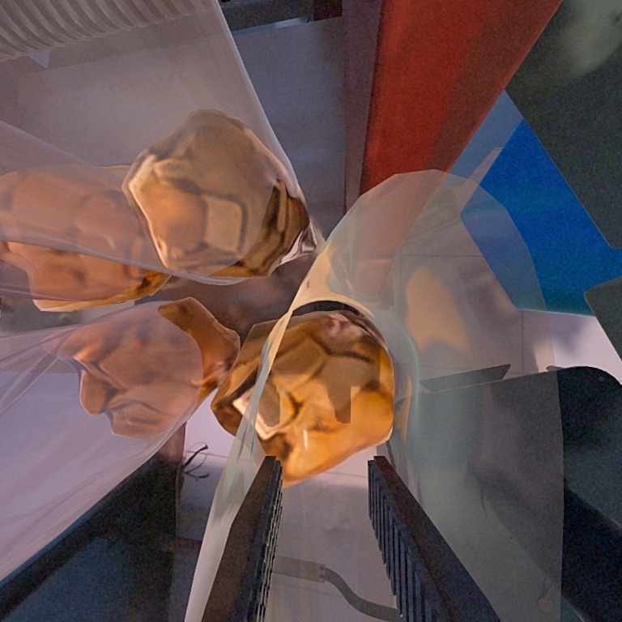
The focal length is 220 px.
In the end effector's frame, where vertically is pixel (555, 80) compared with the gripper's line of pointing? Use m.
0.269m up.
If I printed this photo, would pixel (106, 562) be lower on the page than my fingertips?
Yes.
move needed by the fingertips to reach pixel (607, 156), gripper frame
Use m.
0.226m to the right, 0.200m up, 0.065m forward.
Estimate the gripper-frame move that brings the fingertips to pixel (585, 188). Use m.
0.234m to the right, 0.188m up, 0.086m forward.
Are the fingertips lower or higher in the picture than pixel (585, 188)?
Lower.
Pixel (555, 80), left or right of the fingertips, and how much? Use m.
0.195m to the right.
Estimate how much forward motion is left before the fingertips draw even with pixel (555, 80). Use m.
Around 0.068m.
